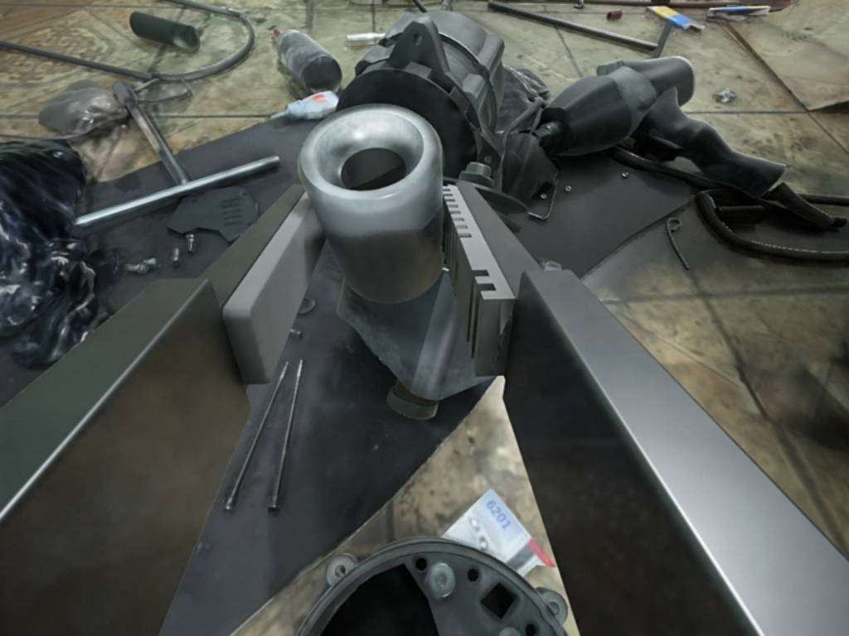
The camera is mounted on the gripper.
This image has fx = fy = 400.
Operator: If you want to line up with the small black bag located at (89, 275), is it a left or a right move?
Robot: left
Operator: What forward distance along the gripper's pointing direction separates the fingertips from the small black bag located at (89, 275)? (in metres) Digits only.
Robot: 0.207
